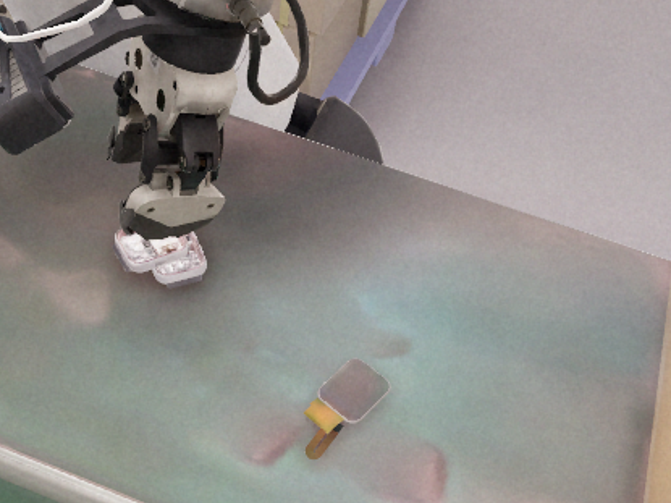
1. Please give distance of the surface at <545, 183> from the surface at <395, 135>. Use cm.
36 cm
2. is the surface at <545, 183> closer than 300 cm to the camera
yes
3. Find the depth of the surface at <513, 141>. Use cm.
198 cm
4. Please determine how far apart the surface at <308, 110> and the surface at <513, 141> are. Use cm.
66 cm
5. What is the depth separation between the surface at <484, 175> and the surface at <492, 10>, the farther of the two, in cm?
44 cm
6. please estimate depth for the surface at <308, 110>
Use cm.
152 cm
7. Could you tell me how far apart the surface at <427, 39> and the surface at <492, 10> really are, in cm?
25 cm
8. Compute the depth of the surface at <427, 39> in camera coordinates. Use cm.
221 cm
